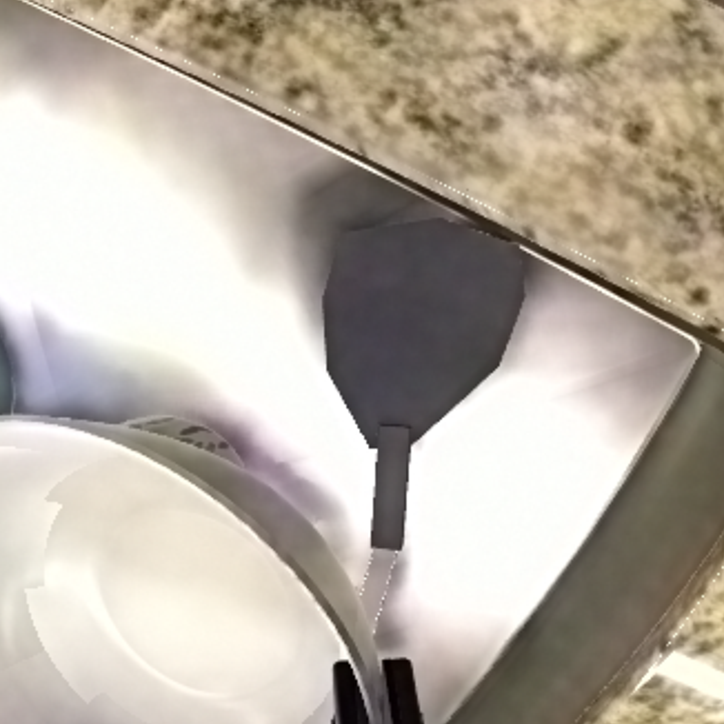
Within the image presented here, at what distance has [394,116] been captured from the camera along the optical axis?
0.673ft

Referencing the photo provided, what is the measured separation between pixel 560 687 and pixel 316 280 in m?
0.23

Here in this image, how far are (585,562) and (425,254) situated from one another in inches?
6.90

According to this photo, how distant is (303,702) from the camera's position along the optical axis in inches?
7.81

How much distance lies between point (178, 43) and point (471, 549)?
0.29 meters

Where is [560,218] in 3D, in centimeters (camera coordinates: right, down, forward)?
(5.7, -3.9, 20.0)

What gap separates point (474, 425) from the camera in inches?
14.67

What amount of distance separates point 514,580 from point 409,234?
0.19 meters

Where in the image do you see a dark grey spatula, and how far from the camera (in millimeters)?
(447, 327), 355 millimeters

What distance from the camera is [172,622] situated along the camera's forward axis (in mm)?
211

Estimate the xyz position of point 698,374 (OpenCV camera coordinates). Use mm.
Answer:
(162, 12, 330)

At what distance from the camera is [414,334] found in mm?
360

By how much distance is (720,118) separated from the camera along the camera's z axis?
18.4cm

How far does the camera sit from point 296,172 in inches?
14.55

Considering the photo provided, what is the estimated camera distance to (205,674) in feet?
0.69
